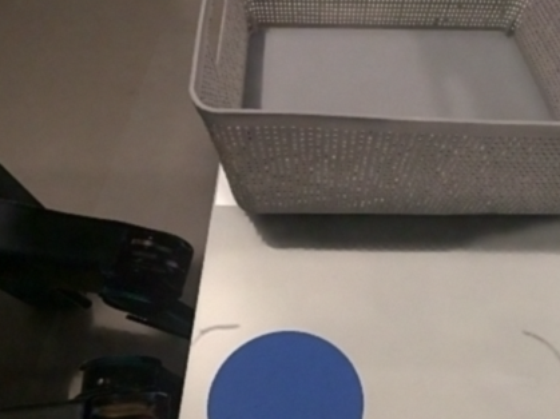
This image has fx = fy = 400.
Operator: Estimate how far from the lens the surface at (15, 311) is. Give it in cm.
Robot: 109.9 cm
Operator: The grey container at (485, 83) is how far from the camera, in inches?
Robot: 16.3 in
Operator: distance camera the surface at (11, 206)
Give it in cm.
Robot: 58.7 cm
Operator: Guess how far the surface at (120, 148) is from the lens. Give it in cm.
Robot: 137.6 cm
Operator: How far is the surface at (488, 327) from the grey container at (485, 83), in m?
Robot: 0.268 m
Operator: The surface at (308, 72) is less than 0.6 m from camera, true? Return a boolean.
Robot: True
